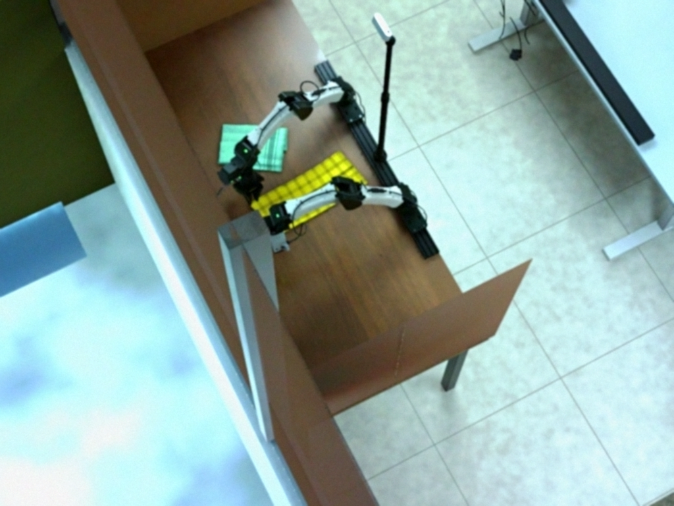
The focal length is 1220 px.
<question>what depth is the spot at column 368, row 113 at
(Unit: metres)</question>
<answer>5.47 meters.</answer>
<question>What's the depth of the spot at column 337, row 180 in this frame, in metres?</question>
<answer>4.09 meters.</answer>
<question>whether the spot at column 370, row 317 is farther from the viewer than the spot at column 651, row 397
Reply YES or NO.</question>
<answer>NO.</answer>
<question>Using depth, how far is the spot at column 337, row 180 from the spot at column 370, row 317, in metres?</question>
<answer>0.54 meters.</answer>
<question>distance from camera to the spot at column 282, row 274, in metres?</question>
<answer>4.38 meters.</answer>
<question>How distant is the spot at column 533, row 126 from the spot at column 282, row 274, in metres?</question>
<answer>1.65 meters.</answer>
